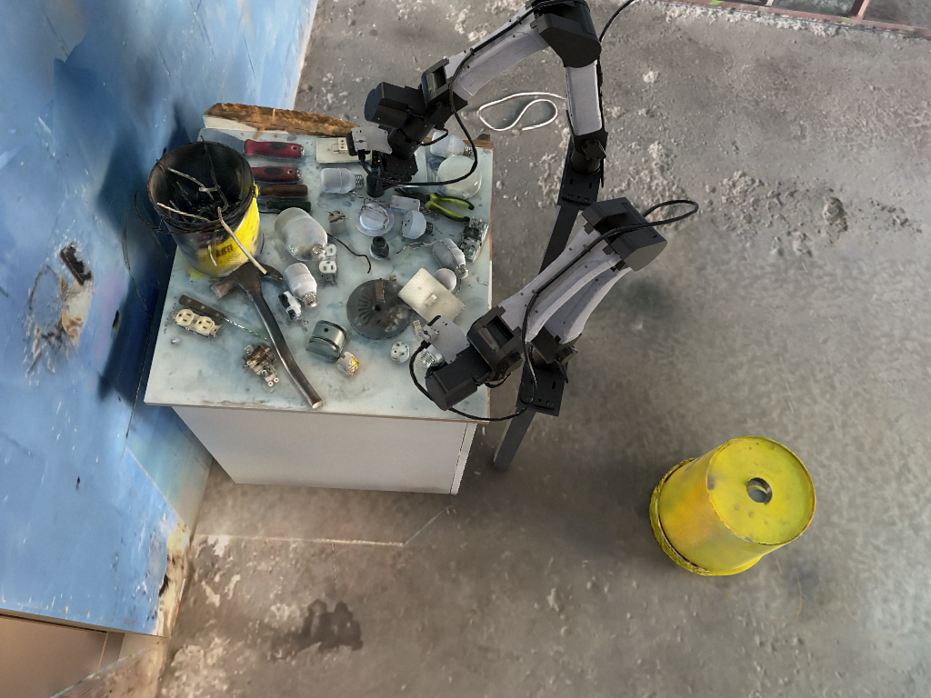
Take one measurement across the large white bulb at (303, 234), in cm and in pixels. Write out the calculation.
Actual size ≈ 7.7 cm
Opposite edges: (288, 250), (317, 221)
Size in the image = √((317 − 288)² + (250 − 221)²) = 41 px
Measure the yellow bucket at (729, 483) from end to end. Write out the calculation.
Actual size ≈ 43.5 cm
Opposite edges: (658, 543), (807, 469)
Size in the image = √((807 − 658)² + (543 − 469)²) = 166 px
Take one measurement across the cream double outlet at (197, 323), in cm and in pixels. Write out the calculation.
Actual size ≈ 9.2 cm
Opposite edges: (171, 313), (217, 331)
Size in the image = √((217 − 171)² + (331 − 313)²) = 49 px
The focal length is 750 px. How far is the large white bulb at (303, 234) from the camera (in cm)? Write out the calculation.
Depth = focal length × actual size / size in the image = 750 × 7.7 / 41 = 140.9 cm
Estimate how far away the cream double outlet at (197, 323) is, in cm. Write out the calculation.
Depth = focal length × actual size / size in the image = 750 × 9.2 / 49 = 140.8 cm
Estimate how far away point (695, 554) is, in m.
1.876
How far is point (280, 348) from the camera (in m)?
1.349
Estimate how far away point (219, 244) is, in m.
1.314
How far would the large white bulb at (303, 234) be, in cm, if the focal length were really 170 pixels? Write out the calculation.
Depth = focal length × actual size / size in the image = 170 × 7.7 / 41 = 31.9 cm
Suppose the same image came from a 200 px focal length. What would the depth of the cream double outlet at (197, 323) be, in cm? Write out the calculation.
Depth = focal length × actual size / size in the image = 200 × 9.2 / 49 = 37.6 cm
